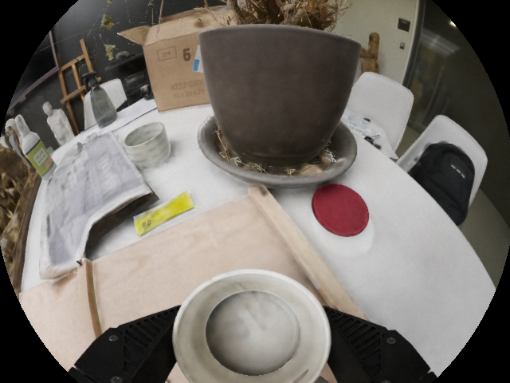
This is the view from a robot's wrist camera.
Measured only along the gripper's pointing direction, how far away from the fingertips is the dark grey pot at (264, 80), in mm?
Still 30 millimeters.
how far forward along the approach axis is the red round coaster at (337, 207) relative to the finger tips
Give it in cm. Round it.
Roughly 12 centimeters ahead of the tips.
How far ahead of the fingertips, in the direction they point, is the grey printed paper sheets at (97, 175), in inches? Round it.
5 inches more.
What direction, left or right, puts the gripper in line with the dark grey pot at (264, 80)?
Right for the dark grey pot at (264, 80).
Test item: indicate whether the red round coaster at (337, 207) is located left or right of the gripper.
Confirmed: right.
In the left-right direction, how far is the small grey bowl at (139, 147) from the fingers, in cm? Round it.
Estimate: 19 centimeters left.
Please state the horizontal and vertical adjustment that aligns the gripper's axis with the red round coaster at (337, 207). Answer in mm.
The gripper should go 115 millimeters right and 77 millimeters up.
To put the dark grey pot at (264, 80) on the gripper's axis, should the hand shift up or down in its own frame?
Move the gripper up.
